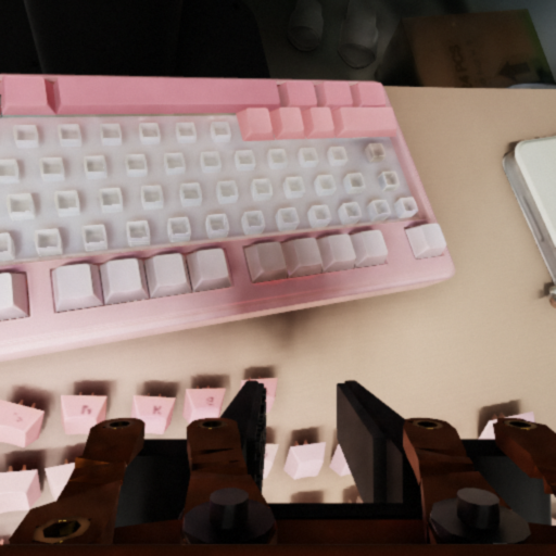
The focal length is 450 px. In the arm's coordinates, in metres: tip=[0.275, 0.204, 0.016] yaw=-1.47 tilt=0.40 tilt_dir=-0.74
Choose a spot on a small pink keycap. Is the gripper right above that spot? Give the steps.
Small pink keycap: at (256, 128)
Spot straight below the gripper: (255, 412)
Offset right in the picture ≈ -0.008 m
Offset up in the picture ≈ 0.146 m
Picture right, in the arm's axes = (cos(yaw), sin(yaw)) = (cos(-1.47), sin(-1.47)) = (0.101, -0.995)
Picture up, in the arm's axes = (-sin(yaw), cos(yaw)) = (0.995, 0.101)
Move = offset right · picture right + offset up · picture up = -0.008 · (0.101, -0.995) + 0.146 · (0.995, 0.101) = (0.144, 0.023) m
Target = tip + move = (0.275, 0.204) + (0.144, 0.023) = (0.419, 0.227) m
Length of the move = √(0.144² + 0.023²) = 0.146 m
Lined up (within 0.02 m)? 0.146 ≥ 0.02, so no
